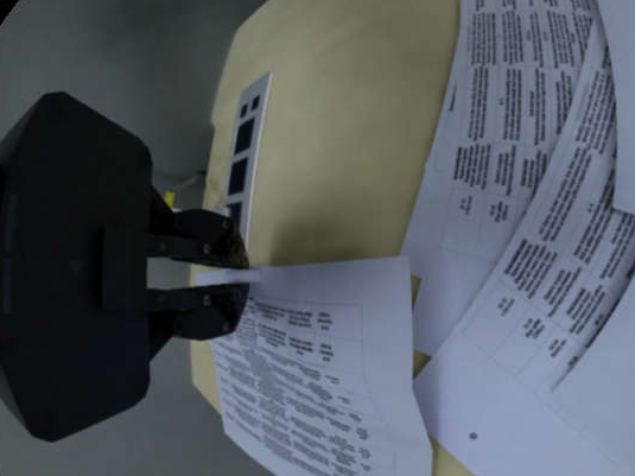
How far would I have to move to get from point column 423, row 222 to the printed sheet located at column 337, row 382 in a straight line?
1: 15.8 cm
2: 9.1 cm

2: 9.1 cm

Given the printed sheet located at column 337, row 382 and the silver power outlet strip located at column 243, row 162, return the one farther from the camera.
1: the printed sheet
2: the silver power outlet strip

2: the silver power outlet strip

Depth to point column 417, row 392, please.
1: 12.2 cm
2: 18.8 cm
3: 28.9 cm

1: 12.2 cm

